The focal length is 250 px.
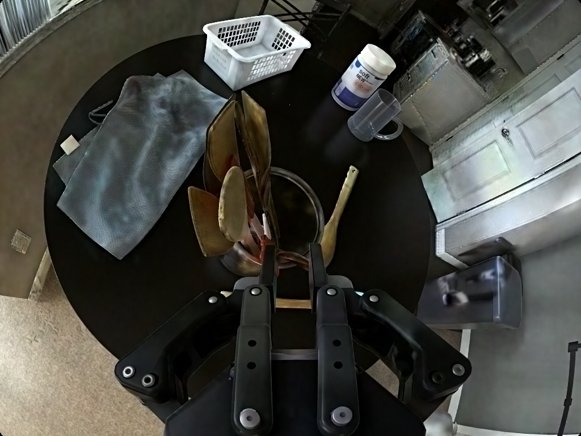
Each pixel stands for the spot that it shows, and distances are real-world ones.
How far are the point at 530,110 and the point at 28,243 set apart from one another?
2845 millimetres

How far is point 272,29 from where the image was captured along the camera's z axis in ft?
2.120

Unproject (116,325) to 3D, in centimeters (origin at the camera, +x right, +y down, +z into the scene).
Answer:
(-29.3, 18.0, 32.0)

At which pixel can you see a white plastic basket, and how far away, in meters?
(226, 65), 0.529 meters

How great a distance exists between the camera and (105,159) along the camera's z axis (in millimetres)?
380

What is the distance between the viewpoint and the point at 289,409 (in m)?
0.060

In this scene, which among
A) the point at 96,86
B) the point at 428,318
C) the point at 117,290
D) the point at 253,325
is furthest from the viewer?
the point at 428,318

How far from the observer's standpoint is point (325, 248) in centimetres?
51.5

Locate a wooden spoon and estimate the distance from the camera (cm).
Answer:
[234,232], 22.8 cm

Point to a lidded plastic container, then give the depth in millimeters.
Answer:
(374, 67), 571 millimeters

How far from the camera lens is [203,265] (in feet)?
1.373

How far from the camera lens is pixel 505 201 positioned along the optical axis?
51.34 inches

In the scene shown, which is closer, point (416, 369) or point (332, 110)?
point (416, 369)

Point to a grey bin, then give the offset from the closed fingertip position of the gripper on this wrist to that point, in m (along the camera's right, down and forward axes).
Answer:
[479,296], offset (1.088, 0.430, 0.948)

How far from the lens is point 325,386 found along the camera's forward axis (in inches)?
2.44

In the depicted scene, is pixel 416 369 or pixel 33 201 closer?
pixel 416 369

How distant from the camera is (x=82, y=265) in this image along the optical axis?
325mm

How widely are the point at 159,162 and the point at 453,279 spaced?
5.521ft

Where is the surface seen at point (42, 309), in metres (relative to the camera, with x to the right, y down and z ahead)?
(-1.179, 0.436, 0.703)

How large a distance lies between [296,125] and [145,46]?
98.5 cm

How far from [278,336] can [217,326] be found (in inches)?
14.58

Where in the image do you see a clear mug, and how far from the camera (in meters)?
(378, 118), 0.616 meters

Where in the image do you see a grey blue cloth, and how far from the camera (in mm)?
[117,172], 386 mm
